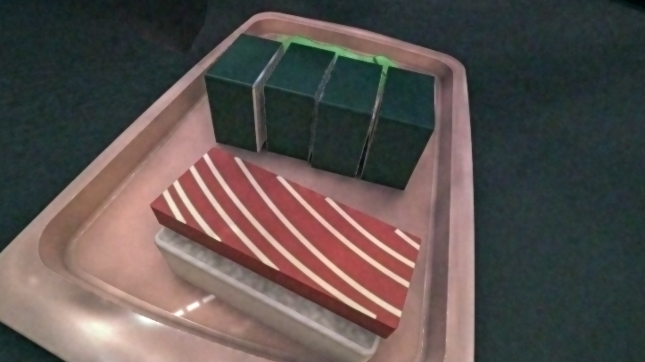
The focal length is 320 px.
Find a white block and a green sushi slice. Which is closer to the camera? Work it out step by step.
White block: pixel (237, 287), depth ≈ 8.9 cm
Green sushi slice: pixel (338, 111), depth ≈ 12.1 cm
Depths: 8.9 < 12.1
Answer: white block
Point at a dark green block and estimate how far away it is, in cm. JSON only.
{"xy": [409, 113], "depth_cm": 12.2}
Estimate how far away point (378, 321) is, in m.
0.077
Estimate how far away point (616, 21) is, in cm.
33.1
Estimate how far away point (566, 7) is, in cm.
34.2
